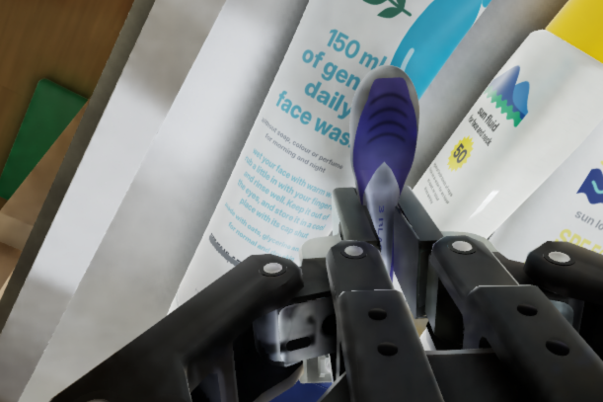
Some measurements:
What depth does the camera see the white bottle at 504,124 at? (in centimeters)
17.7cm
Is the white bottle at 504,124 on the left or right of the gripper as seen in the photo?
right
